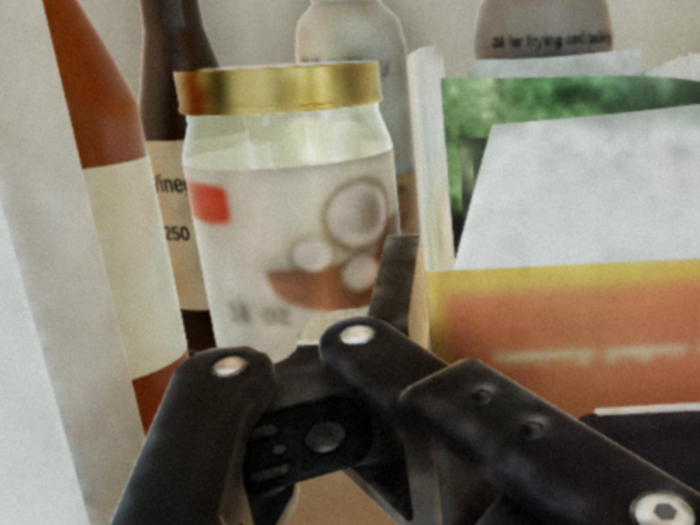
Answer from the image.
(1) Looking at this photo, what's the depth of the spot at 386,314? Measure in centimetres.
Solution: 12.4 centimetres
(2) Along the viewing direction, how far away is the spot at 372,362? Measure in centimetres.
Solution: 10.6 centimetres
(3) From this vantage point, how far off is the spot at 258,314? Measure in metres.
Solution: 0.282 metres
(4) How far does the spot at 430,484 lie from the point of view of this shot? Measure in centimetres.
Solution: 9.5 centimetres
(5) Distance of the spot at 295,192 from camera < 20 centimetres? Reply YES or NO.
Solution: NO
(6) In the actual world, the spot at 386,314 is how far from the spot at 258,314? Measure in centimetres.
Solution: 16.4 centimetres
